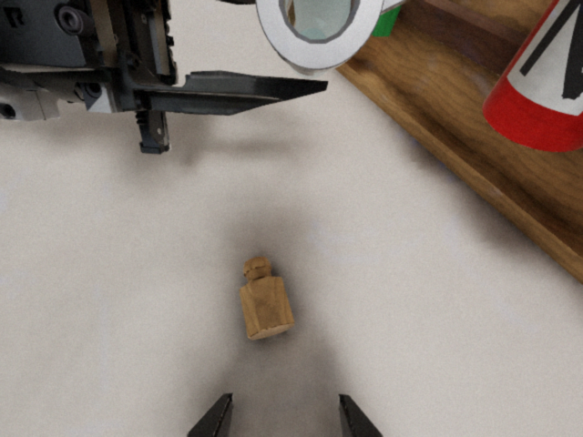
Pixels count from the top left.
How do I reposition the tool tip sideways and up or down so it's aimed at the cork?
left by 0.6cm / up by 1.6cm
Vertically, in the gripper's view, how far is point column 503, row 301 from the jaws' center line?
up by 0.3cm
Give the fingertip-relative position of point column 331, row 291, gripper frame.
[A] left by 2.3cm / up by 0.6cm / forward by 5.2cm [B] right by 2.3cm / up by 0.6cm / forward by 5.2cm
[B] right by 2.3cm / up by 0.6cm / forward by 5.2cm
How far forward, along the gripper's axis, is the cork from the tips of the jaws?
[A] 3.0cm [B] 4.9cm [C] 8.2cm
[A] 3.0cm
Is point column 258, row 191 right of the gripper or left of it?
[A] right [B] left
[B] left
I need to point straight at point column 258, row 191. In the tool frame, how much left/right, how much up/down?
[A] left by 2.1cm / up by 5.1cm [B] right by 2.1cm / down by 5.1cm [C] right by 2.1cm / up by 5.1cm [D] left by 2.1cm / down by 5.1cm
[A] left by 2.1cm / up by 5.1cm
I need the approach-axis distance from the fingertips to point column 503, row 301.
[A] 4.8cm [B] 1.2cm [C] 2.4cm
[A] 4.8cm
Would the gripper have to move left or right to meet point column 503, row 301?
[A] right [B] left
[A] right
